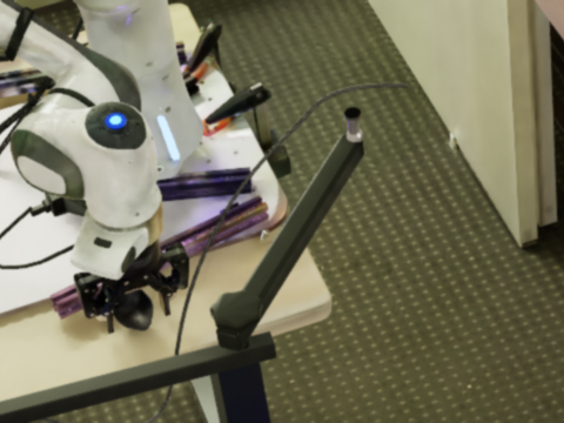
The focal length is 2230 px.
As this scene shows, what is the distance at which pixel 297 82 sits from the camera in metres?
4.309

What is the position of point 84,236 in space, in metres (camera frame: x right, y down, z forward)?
(-0.231, 0.029, 2.599)

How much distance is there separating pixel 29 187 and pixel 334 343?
0.941 meters

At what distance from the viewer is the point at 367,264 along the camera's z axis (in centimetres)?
392.2

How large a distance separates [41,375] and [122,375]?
1.959 feet

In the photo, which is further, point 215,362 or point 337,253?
point 337,253

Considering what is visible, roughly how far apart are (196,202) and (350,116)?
64.7 cm

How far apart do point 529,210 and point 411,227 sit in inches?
9.18

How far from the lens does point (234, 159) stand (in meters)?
2.986

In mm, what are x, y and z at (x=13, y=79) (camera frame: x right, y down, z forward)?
(-377, -185, 3130)

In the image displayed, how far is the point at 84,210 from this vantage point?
105.29 inches

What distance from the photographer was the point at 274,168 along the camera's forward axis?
10.176 feet

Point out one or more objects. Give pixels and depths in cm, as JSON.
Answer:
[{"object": "closet door", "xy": [483, 75], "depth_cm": 379.6}]

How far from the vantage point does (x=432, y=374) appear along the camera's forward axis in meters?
3.715

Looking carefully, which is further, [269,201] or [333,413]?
[333,413]

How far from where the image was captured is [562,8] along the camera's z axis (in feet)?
8.688

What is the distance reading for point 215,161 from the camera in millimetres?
2987

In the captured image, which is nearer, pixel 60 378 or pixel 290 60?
pixel 60 378
